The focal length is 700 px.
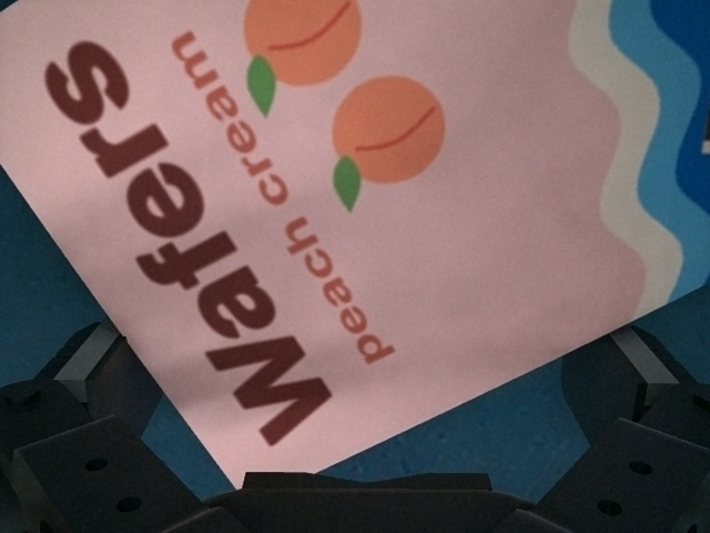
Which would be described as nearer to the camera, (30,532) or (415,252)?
(30,532)

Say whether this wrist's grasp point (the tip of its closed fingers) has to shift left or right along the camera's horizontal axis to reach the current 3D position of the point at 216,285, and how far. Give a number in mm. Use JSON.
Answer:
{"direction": "left", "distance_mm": 26}

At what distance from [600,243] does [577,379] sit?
0.112 ft

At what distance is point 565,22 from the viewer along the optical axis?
0.106 metres

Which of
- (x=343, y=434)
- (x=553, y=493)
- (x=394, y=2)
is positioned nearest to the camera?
(x=553, y=493)

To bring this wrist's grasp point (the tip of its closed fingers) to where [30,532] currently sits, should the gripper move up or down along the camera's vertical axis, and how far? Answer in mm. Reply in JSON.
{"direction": "down", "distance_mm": 19}

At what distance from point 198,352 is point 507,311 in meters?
0.056

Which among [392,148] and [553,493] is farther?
[392,148]

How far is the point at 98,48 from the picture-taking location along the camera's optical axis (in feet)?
0.354

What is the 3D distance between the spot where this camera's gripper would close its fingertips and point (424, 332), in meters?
0.032

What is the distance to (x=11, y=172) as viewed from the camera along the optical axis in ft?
0.377

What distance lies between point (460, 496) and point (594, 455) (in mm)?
16

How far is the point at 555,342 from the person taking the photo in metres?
0.125

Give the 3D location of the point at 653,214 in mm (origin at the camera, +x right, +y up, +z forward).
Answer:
(50, 9, 116)

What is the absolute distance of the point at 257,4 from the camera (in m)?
0.105

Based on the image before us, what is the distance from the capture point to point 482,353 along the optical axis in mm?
125

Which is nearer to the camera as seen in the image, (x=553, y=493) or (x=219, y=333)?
(x=553, y=493)

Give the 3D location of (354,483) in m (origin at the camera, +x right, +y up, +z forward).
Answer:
(0.000, -0.027, 0.087)

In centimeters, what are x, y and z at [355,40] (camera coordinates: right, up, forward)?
(0.0, 3.5, 10.7)

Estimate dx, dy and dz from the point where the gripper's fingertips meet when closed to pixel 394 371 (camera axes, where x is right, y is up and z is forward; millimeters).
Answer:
(5, -5, -28)

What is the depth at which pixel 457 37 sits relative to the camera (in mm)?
107

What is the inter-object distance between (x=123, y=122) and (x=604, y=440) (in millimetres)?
85

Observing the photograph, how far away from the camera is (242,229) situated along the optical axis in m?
0.117

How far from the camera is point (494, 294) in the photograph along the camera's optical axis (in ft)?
0.397

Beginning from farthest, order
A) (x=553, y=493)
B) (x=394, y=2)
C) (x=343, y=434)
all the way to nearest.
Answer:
(x=343, y=434) → (x=394, y=2) → (x=553, y=493)

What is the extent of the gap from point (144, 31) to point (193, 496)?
0.231 ft
